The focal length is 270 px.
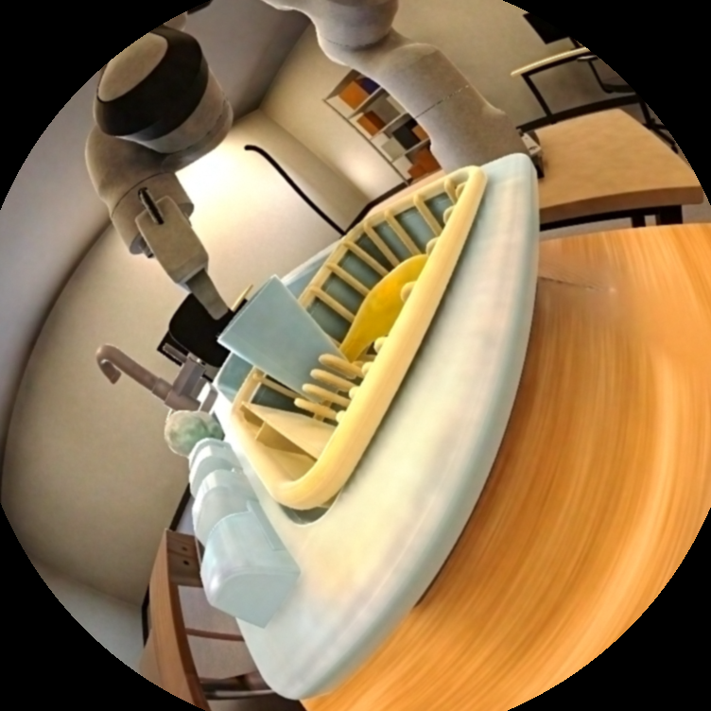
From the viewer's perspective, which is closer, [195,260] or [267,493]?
[267,493]

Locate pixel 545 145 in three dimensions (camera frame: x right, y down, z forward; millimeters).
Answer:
(332, -370, 274)

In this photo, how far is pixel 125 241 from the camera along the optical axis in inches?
7.06

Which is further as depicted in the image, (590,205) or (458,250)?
(590,205)

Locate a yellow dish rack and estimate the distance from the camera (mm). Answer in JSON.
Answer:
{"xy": [309, 449], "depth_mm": 78}

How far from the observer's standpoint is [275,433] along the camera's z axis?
11.6 centimetres

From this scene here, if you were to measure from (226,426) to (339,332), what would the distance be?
0.113 m

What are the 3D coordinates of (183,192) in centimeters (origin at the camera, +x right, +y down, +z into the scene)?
(-17.9, -17.0, 19.9)

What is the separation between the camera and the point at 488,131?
23.6 cm

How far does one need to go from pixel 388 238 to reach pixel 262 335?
134 millimetres

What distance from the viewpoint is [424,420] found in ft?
0.201

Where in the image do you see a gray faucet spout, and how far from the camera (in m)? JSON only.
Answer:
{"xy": [133, 371], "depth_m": 0.217}

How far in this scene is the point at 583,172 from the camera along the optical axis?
0.604 feet

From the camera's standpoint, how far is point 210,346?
5.805 feet

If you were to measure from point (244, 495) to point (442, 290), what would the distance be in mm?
105

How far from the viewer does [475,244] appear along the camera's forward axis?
0.282ft

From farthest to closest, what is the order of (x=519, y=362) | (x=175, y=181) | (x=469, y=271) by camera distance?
(x=175, y=181), (x=469, y=271), (x=519, y=362)

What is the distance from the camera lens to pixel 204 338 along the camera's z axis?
5.698ft

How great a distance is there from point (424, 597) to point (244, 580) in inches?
3.70
